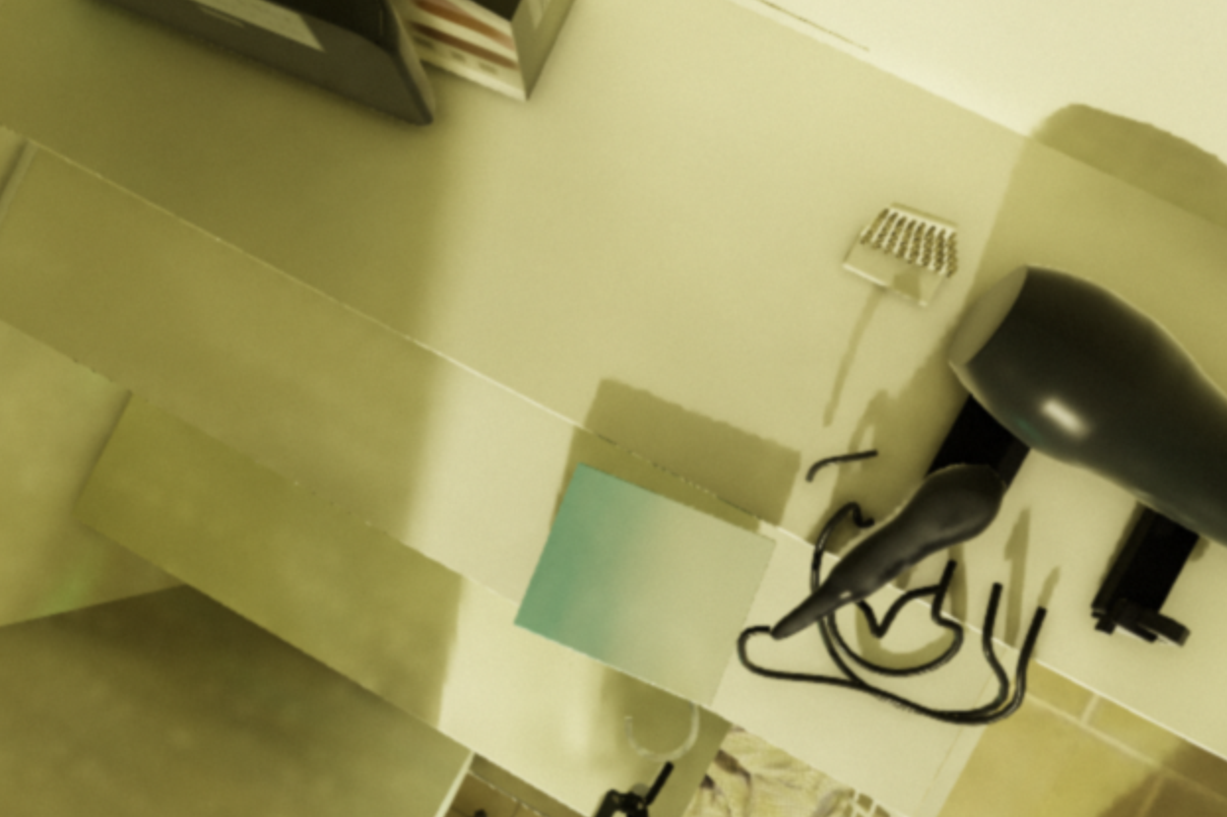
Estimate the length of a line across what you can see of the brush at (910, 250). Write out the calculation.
Real size ≈ 5.9 cm
Edge pixels: (862, 227), (954, 272)
Size in the image = √((954 - 862)² + (272 - 227)²) = 102 px
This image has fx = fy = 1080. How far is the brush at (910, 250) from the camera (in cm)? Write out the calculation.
Distance from the camera = focal length · real size / size in the image = 1080 · 5.9 / 102 = 62.5 cm
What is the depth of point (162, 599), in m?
1.621
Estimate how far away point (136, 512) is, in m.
1.231
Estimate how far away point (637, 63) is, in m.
0.696
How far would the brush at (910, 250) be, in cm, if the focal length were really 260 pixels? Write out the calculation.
Distance from the camera = focal length · real size / size in the image = 260 · 5.9 / 102 = 15.0 cm
